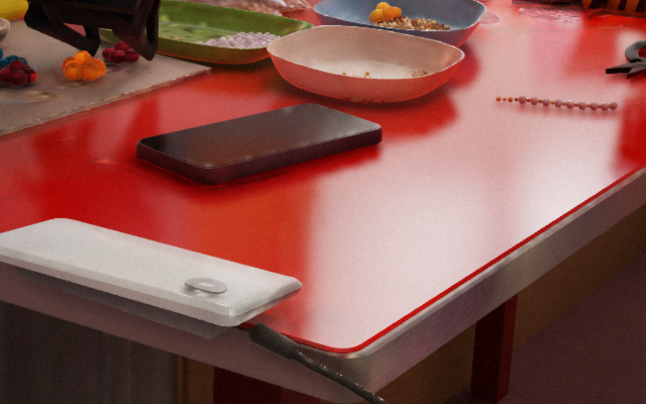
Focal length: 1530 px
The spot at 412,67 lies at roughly 118.4 centimetres from the camera.
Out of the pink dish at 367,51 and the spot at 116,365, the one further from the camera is the spot at 116,365.
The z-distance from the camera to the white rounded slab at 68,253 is 76.9 centimetres.
